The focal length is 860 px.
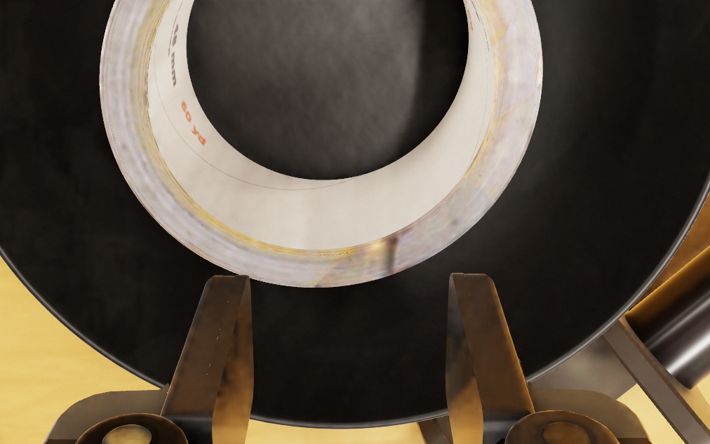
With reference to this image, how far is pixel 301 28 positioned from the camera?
0.236 metres

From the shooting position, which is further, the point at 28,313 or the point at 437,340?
the point at 28,313

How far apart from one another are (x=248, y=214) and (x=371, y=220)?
3.0 cm

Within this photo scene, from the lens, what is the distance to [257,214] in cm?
21.6

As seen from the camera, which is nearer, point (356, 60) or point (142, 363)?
point (142, 363)

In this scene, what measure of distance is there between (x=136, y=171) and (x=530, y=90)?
0.090 metres

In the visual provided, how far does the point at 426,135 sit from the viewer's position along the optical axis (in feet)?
0.812

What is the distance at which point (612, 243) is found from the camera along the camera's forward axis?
213 mm

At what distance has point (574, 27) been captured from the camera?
0.224 m

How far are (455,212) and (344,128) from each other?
2.33 inches

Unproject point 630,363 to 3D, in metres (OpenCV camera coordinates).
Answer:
(0.074, 0.038, 0.233)

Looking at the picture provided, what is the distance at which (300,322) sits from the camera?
0.242 m

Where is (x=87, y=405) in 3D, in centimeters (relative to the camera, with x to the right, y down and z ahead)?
(-3.1, 2.1, 10.1)

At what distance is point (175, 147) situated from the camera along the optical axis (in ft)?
0.676

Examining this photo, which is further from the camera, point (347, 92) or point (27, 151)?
point (347, 92)

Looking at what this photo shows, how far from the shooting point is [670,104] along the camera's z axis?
0.202 metres

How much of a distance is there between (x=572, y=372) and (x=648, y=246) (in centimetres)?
8.2
